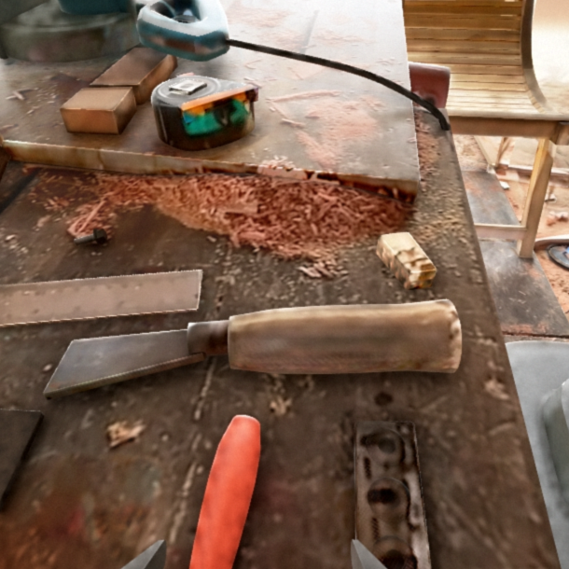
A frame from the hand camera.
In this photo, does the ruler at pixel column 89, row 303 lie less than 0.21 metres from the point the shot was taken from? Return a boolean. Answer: false
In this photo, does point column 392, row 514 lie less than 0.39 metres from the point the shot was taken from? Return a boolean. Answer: true
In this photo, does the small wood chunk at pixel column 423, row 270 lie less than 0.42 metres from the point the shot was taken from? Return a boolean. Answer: true
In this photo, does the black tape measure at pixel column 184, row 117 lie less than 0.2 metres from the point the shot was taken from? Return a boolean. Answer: false
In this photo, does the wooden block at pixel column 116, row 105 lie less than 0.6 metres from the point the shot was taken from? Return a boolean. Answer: true
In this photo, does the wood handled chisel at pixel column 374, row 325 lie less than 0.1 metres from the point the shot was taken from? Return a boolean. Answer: false
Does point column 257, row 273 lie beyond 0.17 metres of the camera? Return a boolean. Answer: true
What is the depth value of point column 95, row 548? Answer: about 0.210 metres
